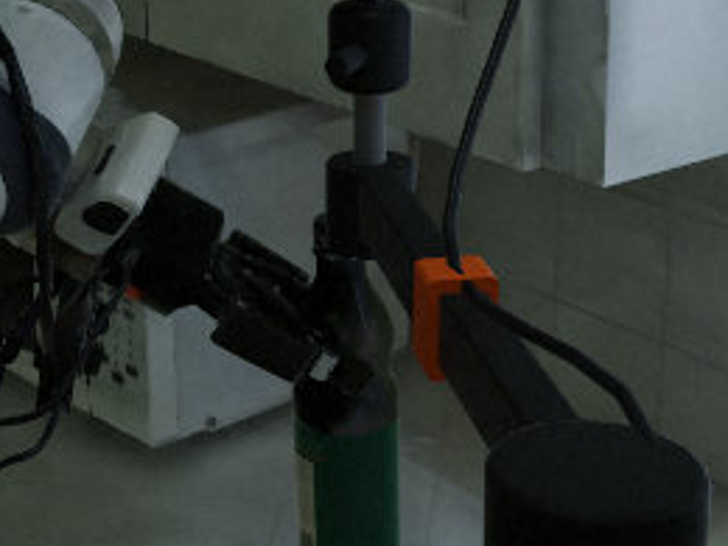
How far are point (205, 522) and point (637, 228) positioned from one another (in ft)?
1.290

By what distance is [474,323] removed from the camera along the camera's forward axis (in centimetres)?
51.4

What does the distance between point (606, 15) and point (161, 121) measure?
0.264 meters

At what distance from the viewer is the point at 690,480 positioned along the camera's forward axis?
0.414 metres

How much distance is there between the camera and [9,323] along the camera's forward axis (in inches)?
54.56

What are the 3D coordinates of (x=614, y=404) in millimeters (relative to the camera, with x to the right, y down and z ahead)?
(195, 102, 1354)

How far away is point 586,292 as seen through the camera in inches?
53.05

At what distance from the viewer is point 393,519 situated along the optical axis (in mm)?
1066

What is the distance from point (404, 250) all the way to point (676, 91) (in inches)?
12.92

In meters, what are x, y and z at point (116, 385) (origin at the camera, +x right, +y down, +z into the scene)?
(-0.193, 0.088, 1.292)

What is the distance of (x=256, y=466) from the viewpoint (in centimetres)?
129.9

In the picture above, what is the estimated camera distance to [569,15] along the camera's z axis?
0.840m

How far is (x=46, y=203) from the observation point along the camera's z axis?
2.741ft
